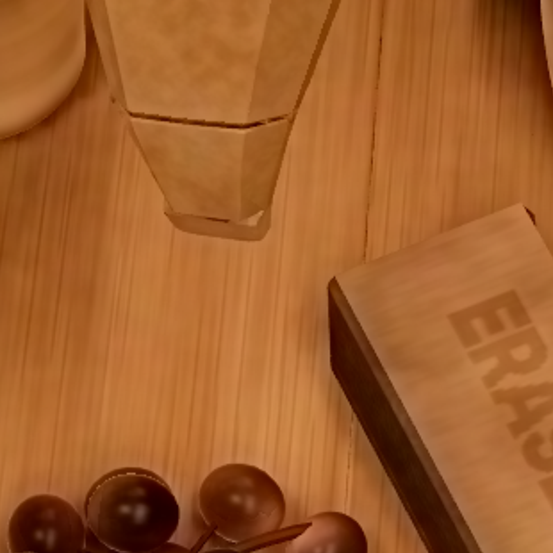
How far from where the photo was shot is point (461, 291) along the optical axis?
4.012 ft

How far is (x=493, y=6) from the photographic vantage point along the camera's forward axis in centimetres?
132.0

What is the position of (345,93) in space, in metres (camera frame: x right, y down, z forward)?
(0.018, -0.049, 1.306)

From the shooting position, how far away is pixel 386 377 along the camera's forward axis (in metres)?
1.211

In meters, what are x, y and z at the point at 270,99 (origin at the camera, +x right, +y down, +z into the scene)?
(-0.001, -0.039, 1.060)

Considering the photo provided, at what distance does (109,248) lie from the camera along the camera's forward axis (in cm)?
128.2

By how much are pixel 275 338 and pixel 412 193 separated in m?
0.057

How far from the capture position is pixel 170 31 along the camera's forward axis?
3.453ft

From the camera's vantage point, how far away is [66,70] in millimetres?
1295

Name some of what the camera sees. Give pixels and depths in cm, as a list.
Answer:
- dark purple grapes (125, 516): 120.0 cm

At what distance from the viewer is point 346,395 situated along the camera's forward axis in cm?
125.1

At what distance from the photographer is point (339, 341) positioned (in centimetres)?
123.5

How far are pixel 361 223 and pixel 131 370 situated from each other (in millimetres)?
74

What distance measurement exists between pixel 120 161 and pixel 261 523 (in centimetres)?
12.6
